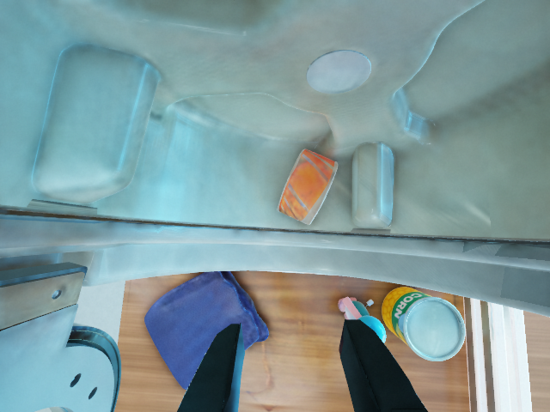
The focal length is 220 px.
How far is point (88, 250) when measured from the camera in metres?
0.13

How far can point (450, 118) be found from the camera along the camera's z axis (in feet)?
0.51

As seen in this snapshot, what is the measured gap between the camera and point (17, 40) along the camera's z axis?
0.07 meters

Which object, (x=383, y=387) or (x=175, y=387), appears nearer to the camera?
(x=383, y=387)

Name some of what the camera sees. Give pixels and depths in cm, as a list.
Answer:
- corn can (442, 341): 24.2 cm

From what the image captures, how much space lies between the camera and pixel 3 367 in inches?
3.69

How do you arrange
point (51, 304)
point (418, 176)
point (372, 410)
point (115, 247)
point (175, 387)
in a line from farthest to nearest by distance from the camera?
point (175, 387) > point (418, 176) > point (115, 247) > point (51, 304) > point (372, 410)

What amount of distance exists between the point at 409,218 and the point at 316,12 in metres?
0.15

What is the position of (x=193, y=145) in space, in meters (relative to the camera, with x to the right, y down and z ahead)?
(-0.062, -0.046, 0.170)

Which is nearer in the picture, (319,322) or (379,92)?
(379,92)

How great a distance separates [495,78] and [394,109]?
0.167ft

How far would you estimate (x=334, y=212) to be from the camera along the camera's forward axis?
205mm

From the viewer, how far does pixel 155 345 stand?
0.29 meters

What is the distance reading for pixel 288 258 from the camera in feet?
0.72

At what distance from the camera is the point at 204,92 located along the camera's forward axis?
0.397ft

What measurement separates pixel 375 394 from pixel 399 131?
15.0cm

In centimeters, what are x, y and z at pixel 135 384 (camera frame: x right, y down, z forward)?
(-18.1, 23.1, 28.7)

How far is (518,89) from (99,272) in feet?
0.86
